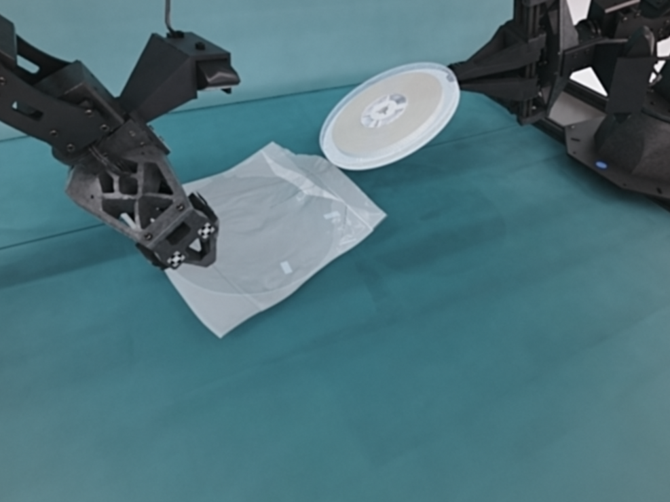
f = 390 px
What depth would a depth sensor at the camera report for the white reel at column 429, row 108?
A) 444 mm B) 862 mm C) 1672 mm D) 3242 mm
Answer: A) 444 mm
Is the separation between the spot at pixel column 237, row 422 and the camera under 700 mm?
A) No B) Yes
Answer: B) Yes
What depth would a depth sensor at the camera report for the spot at pixel column 610, row 74?
A) 794 mm B) 1571 mm C) 203 mm D) 401 mm
Answer: D) 401 mm
What's the camera's distance to the spot at pixel column 14, row 228?
A) 210 mm B) 419 mm
Answer: B) 419 mm
